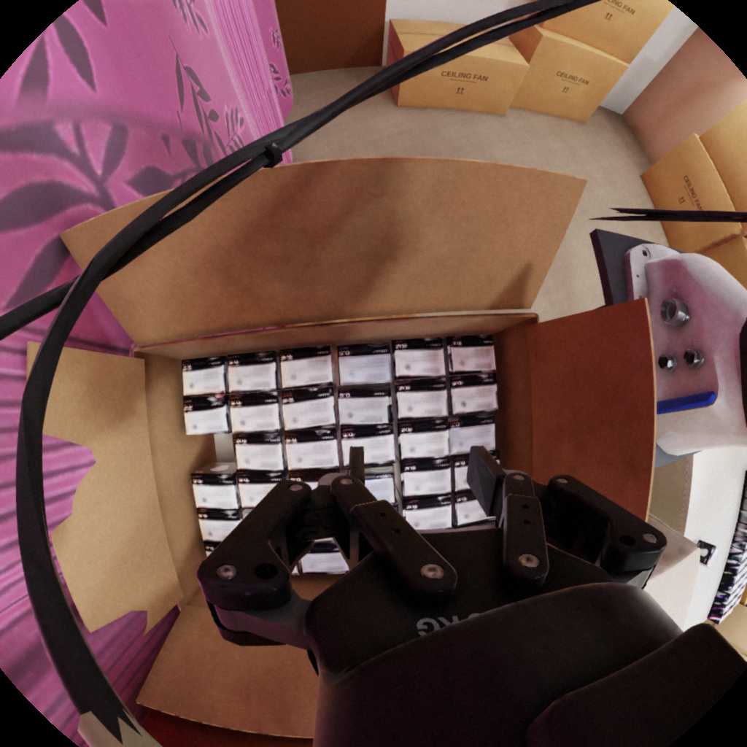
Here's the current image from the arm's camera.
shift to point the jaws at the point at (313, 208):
left: 5.5 centimetres, up: 13.5 centimetres
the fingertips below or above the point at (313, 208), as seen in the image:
below
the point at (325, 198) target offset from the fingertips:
left: 4.8 centimetres, up: 14.0 centimetres, forward: 1.3 centimetres
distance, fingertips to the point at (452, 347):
16.9 centimetres
